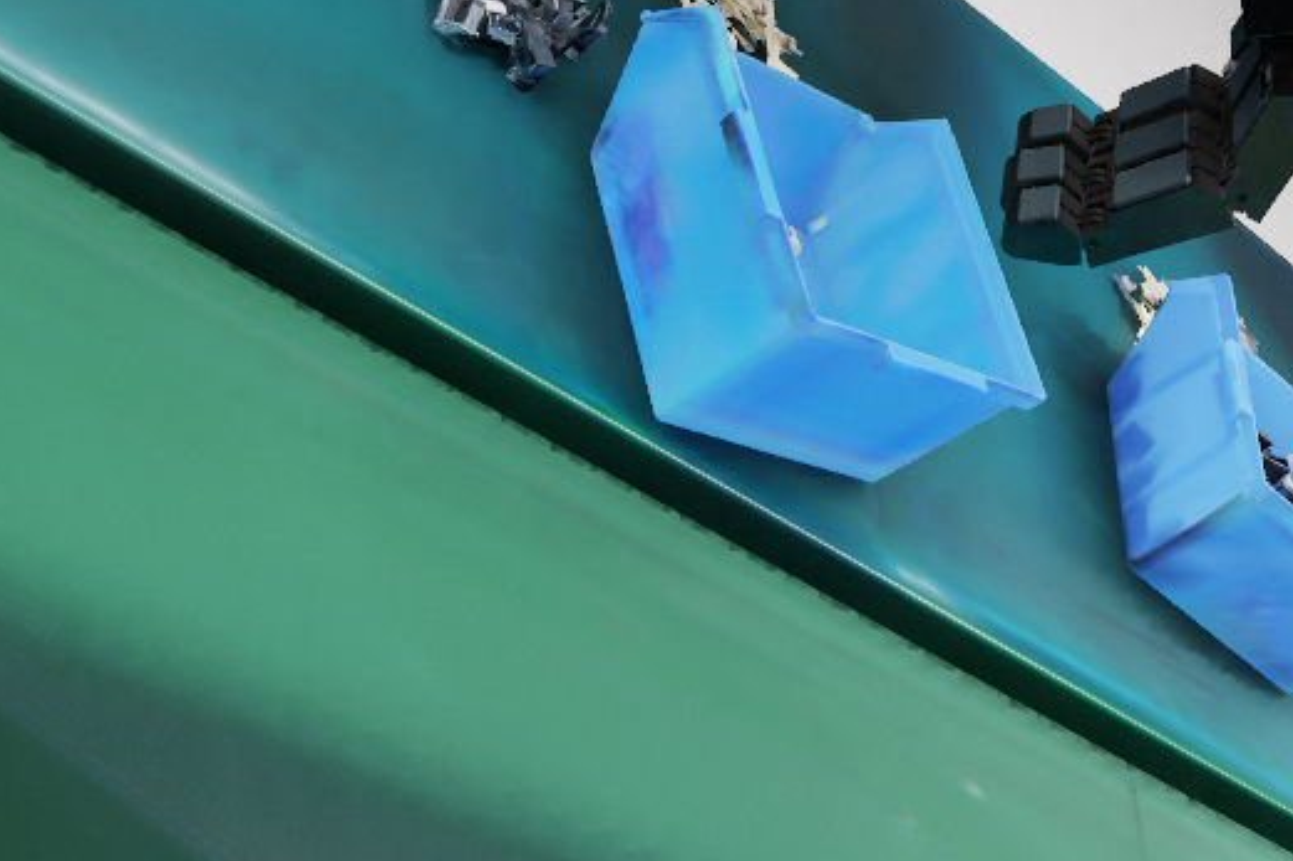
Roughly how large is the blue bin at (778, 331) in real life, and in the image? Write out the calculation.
Actual span ≈ 16.7 cm
Edges: (708, 5), (877, 481)
Span in the image = √((877 − 708)² + (481 − 5)²) = 505 px
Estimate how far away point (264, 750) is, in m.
0.526
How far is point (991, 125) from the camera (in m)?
1.006
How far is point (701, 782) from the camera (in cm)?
63.8
